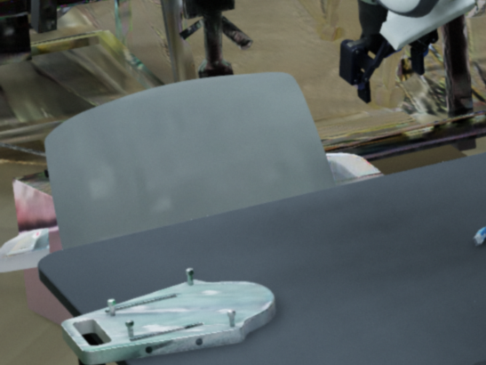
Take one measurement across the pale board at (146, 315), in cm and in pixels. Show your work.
True span ≈ 28.6 cm
Endpoints: (61, 329), (274, 296)
Apparent span = √((274 - 61)² + (329 - 296)²) = 216 px
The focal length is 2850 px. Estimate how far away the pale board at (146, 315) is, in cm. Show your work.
Distance from the camera = focal length × true span / apparent span = 2850 × 28.6 / 216 = 377.4 cm
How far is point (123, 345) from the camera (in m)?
3.72
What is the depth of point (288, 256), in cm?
401.8
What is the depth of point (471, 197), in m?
4.19
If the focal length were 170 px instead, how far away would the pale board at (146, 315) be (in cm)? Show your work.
Distance from the camera = focal length × true span / apparent span = 170 × 28.6 / 216 = 22.5 cm
